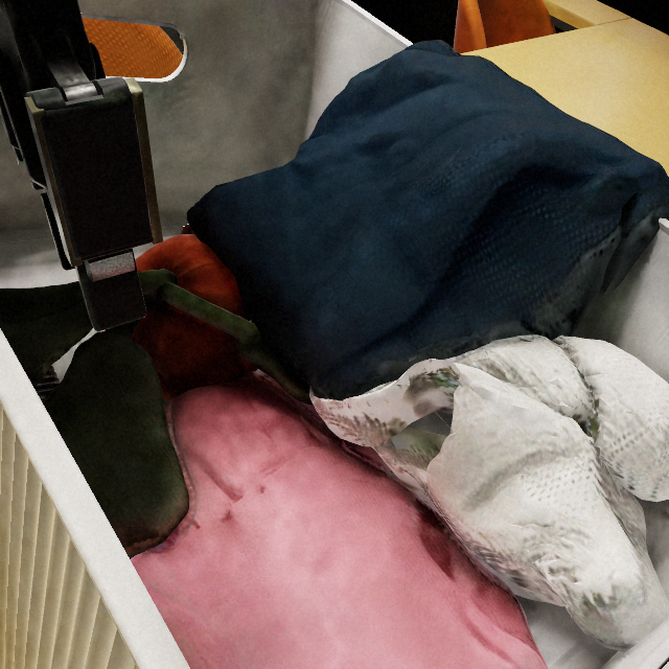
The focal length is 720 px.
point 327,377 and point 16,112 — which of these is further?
point 327,377

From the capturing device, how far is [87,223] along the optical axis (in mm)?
235

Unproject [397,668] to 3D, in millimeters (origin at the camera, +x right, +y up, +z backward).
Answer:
(23, -121, -259)

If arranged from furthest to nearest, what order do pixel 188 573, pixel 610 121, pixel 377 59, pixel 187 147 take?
pixel 610 121, pixel 187 147, pixel 377 59, pixel 188 573

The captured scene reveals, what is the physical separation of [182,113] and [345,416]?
0.239 m

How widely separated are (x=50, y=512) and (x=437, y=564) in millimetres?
190

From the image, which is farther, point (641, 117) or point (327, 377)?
point (641, 117)

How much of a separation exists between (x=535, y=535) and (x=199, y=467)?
138 mm

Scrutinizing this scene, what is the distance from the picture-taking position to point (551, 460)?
286 mm

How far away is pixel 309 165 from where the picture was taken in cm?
36.1

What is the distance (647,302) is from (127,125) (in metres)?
0.236

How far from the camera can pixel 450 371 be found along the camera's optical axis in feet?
0.876

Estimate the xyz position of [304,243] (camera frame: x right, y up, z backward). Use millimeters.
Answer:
(-13, 40, -310)

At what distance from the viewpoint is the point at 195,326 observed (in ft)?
1.040

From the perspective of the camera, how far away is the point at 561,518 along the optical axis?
278 millimetres

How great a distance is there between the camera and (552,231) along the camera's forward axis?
302mm

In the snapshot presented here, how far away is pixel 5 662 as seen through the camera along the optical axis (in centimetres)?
19.5
